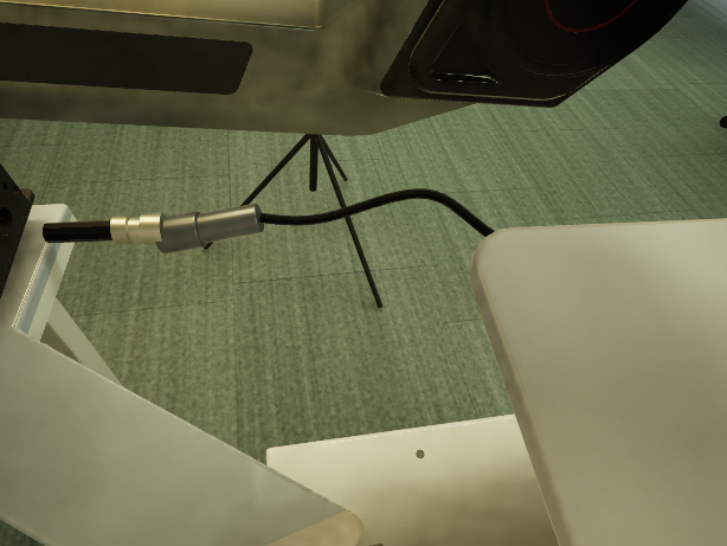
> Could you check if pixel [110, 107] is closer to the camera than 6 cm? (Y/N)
N.
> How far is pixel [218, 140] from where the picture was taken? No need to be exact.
Around 155 cm.
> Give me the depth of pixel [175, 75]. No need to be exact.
It's roughly 14 cm from the lens.
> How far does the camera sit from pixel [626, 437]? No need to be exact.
It's roughly 17 cm from the lens.
